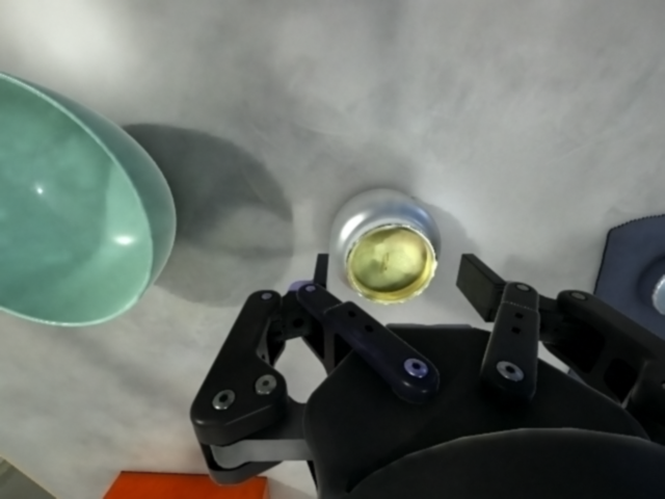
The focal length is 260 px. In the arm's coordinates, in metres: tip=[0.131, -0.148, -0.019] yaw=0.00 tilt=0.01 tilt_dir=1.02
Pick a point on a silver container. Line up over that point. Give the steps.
Silver container: at (383, 241)
Where the gripper would land: (388, 254)
Gap right in the picture ≈ -0.004 m
Gap up in the picture ≈ 0.008 m
Picture right, in the arm's axes = (cos(yaw), sin(yaw)) = (cos(0.00), sin(0.00)) = (1.000, 0.000)
Picture up, in the arm's axes = (-sin(yaw), cos(yaw)) = (0.000, 1.000)
Move = gap right × picture right + gap up × picture up = -0.004 × (1.000, 0.000) + 0.008 × (0.000, 1.000) = (-0.004, 0.008) m
New position = tip + move = (0.131, -0.148) + (-0.004, 0.008) = (0.127, -0.140) m
Distance to move = √((-0.004)² + 0.008²) = 0.009 m
Lined up before the move (within 0.02 m)? 0.009 < 0.02, so yes
